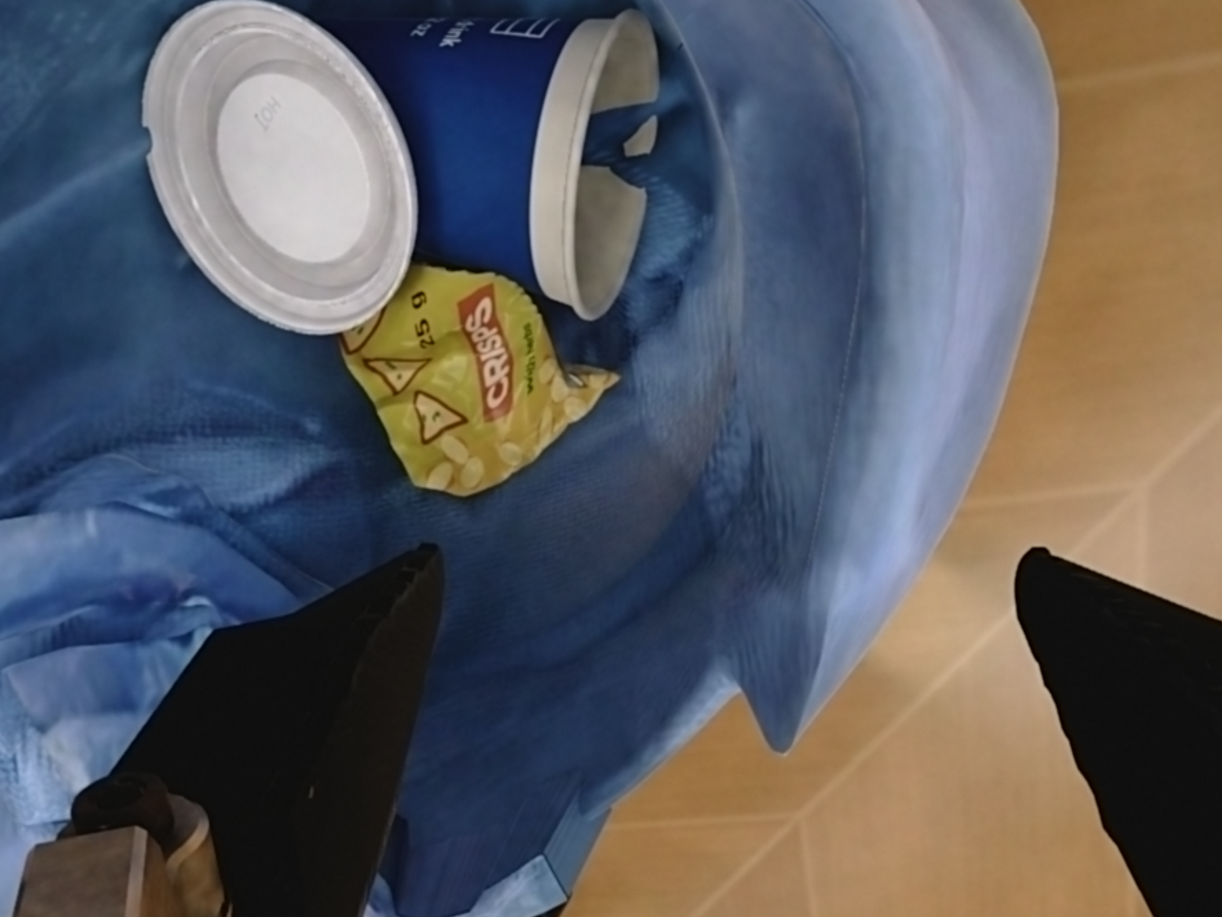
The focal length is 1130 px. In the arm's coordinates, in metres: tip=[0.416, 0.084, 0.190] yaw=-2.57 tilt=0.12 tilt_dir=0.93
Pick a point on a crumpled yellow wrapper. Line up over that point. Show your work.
Crumpled yellow wrapper: pixel (471, 426)
Spot straight below the gripper: (756, 329)
Gap right in the image ≈ -0.088 m
Gap up in the image ≈ -0.060 m
Image right, in the arm's axes = (cos(yaw), sin(yaw)) = (cos(-2.57), sin(-2.57)) = (-0.841, -0.541)
Image up, in the arm's axes = (-sin(yaw), cos(yaw)) = (0.541, -0.841)
Move = gap right · image right + gap up · image up = -0.088 · (-0.841, -0.541) + (-0.060) · (0.541, -0.841) = (0.042, 0.098) m
Goal = tip + move = (0.416, 0.084) + (0.042, 0.098) = (0.458, 0.182) m
Length of the move = √(0.042² + 0.098²) = 0.107 m
Lined up already (within 0.02 m)? 0.107 ≥ 0.02, so no
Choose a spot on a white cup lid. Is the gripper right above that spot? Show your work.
White cup lid: pixel (240, 160)
Spot straight below the gripper: (756, 329)
Gap right in the image ≈ -0.155 m
Gap up in the image ≈ 0.015 m
Image right, in the arm's axes = (cos(yaw), sin(yaw)) = (cos(-2.57), sin(-2.57)) = (-0.841, -0.541)
Image up, in the arm's axes = (-sin(yaw), cos(yaw)) = (0.541, -0.841)
Move = gap right · image right + gap up · image up = -0.155 · (-0.841, -0.541) + 0.015 · (0.541, -0.841) = (0.138, 0.071) m
Goal = tip + move = (0.416, 0.084) + (0.138, 0.071) = (0.554, 0.155) m
Length of the move = √(0.138² + 0.071²) = 0.155 m
Lined up (within 0.02 m)? 0.155 ≥ 0.02, so no
